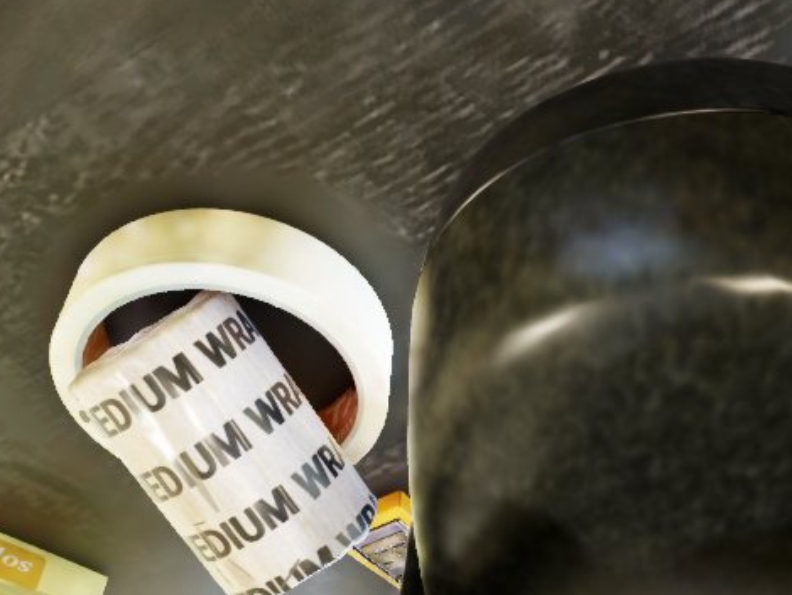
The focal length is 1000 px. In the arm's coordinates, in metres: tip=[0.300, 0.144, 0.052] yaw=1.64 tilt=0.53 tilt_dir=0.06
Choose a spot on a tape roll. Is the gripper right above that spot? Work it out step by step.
Tape roll: pixel (223, 245)
Where the gripper would land: (595, 157)
Offset right in the picture ≈ -0.096 m
Offset up in the picture ≈ -0.018 m
Picture right, in the arm's axes = (cos(yaw), sin(yaw)) = (cos(1.64), sin(1.64)) = (-0.069, 0.998)
Picture up, in the arm's axes = (-sin(yaw), cos(yaw)) = (-0.998, -0.069)
Move = offset right · picture right + offset up · picture up = -0.096 · (-0.069, 0.998) + (-0.018) · (-0.998, -0.069) = (0.025, -0.095) m
Target = tip + move = (0.300, 0.144) + (0.025, -0.095) = (0.325, 0.049) m
Length of the move = √(0.025² + (-0.095)²) = 0.098 m
Lined up (within 0.02 m)? 0.098 ≥ 0.02, so no
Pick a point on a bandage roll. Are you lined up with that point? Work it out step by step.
Bandage roll: pixel (173, 418)
Where the gripper would land: (595, 157)
Offset right in the picture ≈ -0.106 m
Offset up in the picture ≈ -0.046 m
Picture right, in the arm's axes = (cos(yaw), sin(yaw)) = (cos(1.64), sin(1.64)) = (-0.069, 0.998)
Picture up, in the arm's axes = (-sin(yaw), cos(yaw)) = (-0.998, -0.069)
Move = offset right · picture right + offset up · picture up = -0.106 · (-0.069, 0.998) + (-0.046) · (-0.998, -0.069) = (0.053, -0.103) m
Target = tip + move = (0.300, 0.144) + (0.053, -0.103) = (0.353, 0.041) m
Length of the move = √(0.053² + (-0.103)²) = 0.116 m
Lined up (within 0.02 m)? 0.116 ≥ 0.02, so no
